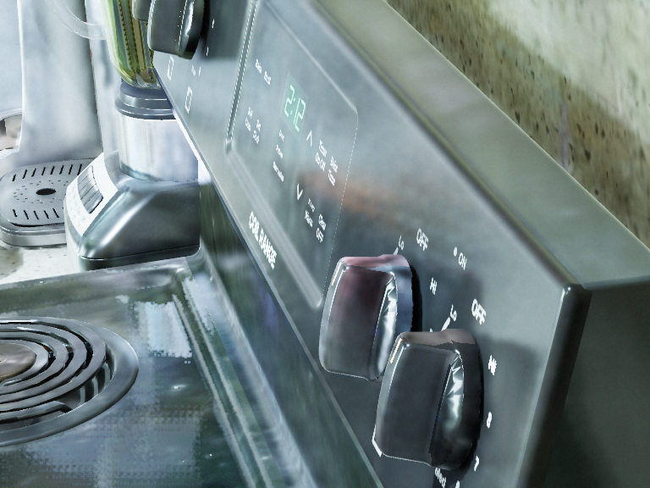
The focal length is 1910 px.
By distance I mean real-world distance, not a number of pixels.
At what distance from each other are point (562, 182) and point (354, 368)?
11.8 cm

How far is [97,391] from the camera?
1.254 meters

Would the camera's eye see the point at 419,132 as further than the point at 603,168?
No

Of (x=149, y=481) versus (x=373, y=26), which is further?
(x=149, y=481)

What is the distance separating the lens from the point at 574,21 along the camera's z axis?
88.2cm

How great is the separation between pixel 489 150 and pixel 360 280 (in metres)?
0.071

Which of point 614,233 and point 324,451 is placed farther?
point 324,451

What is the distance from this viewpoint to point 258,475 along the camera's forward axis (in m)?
1.091

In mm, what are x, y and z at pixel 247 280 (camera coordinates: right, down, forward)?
(-49, 23, 1205)

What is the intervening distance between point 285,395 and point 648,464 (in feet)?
1.593

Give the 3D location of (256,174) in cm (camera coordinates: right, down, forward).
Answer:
(-3.7, -3.7, 102.5)

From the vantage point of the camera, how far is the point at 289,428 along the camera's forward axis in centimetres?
110.5

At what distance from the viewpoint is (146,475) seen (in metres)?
1.111

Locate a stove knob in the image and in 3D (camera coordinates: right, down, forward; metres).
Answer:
[448,399], at (0.044, 0.055, 0.675)

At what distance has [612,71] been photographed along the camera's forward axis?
842 mm

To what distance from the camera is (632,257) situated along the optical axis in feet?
2.078

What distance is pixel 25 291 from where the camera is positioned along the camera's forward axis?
135.7cm

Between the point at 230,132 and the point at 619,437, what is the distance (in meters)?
0.495
